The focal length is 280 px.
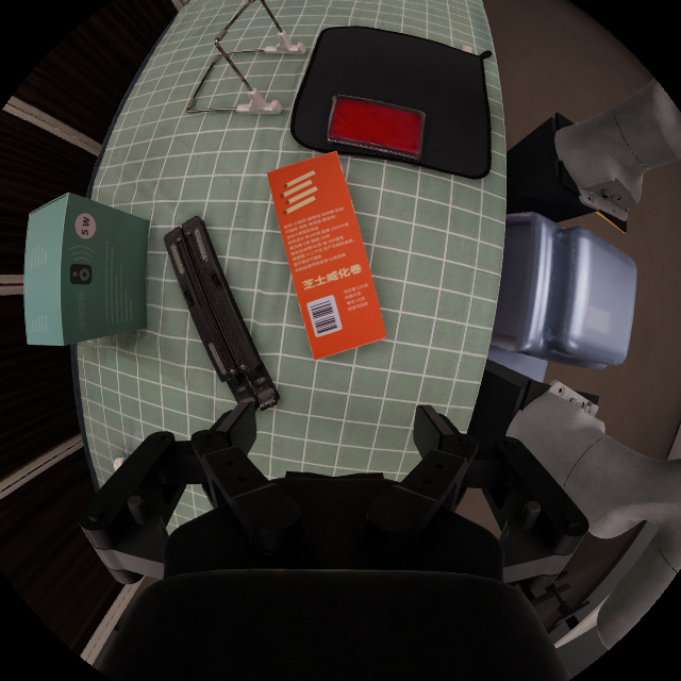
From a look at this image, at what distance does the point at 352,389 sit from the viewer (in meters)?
0.362

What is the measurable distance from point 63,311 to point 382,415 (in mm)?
406

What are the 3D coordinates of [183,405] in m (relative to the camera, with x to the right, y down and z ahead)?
(-0.232, 0.097, 0.365)

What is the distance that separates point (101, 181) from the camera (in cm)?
30.1

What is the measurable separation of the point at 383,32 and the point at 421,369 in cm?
56.9

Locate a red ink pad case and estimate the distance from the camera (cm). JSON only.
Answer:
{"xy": [370, 116], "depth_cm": 29.2}

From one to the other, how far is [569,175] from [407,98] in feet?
0.983

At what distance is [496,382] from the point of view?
44.0 cm

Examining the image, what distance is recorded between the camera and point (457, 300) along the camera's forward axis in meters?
0.345

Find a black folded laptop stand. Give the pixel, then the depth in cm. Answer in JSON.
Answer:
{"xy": [215, 305], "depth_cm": 32.8}

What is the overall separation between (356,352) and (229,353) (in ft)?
0.530

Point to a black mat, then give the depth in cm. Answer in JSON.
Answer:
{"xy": [338, 56], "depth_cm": 28.0}

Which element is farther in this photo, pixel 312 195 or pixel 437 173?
pixel 437 173

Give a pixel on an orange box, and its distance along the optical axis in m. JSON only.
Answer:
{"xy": [326, 249], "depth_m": 0.287}

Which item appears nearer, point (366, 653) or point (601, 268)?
point (366, 653)

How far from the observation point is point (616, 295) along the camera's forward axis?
31.3 cm

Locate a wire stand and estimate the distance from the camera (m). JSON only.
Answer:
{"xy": [273, 109], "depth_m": 0.289}

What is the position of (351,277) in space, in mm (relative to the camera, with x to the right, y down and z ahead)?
(12, -67, 292)

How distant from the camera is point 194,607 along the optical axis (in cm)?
1.7

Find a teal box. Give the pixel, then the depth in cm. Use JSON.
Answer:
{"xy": [98, 260], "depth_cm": 23.4}

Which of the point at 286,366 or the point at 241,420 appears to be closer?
the point at 241,420

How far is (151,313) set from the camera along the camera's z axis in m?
0.341

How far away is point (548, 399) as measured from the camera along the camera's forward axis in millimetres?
344
